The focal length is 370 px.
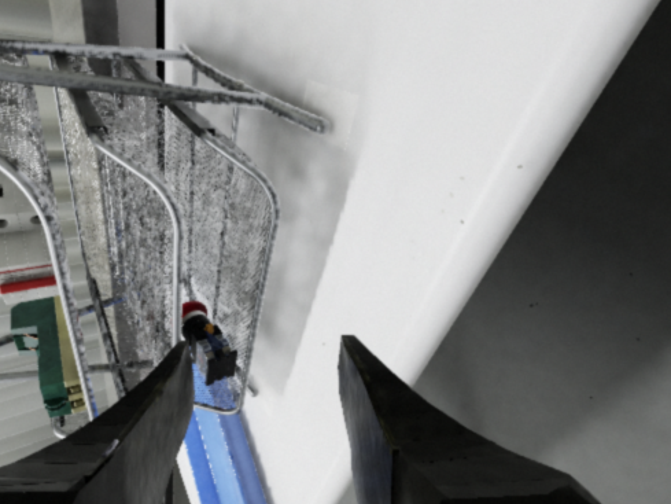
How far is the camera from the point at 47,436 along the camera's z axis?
4.592 ft

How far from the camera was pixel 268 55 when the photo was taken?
277mm

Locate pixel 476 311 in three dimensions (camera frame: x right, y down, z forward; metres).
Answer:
(0.362, 0.165, 1.086)

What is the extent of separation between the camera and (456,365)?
1.16m

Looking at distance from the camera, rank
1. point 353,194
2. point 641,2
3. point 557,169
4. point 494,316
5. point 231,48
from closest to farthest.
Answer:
point 641,2 → point 353,194 → point 231,48 → point 557,169 → point 494,316

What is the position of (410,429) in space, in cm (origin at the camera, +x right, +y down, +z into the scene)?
(1.4, 3.7, 7.8)

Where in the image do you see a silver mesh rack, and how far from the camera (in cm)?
[91, 114], 18.4 cm

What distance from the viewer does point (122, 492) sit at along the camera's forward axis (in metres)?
0.06

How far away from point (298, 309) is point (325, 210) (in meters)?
0.09

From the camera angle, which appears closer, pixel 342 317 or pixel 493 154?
pixel 493 154

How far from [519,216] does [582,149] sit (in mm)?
818

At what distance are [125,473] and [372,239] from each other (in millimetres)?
176

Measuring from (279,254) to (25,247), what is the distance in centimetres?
17.9

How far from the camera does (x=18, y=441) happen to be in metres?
1.33

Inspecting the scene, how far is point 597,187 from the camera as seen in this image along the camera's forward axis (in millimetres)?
852

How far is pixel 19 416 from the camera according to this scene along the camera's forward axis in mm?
1282

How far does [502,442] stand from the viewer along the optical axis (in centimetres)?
108.4

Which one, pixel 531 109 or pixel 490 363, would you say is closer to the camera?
pixel 531 109
